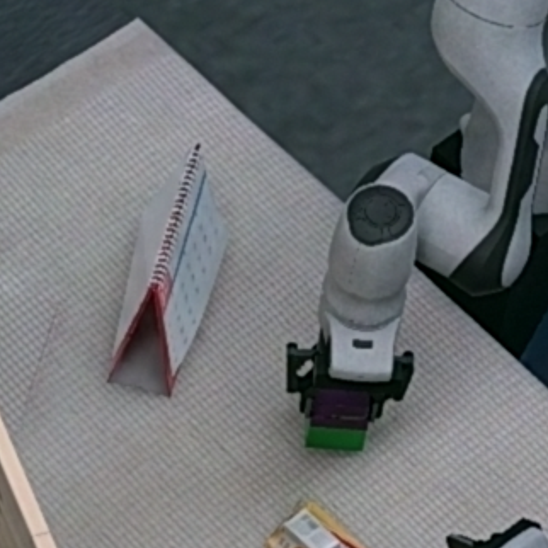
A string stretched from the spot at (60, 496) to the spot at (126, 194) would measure 0.4 m.
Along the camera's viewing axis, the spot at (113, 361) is 4.6 m out.
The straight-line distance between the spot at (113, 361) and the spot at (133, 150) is 0.3 m.
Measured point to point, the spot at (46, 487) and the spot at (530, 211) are 0.6 m apart.
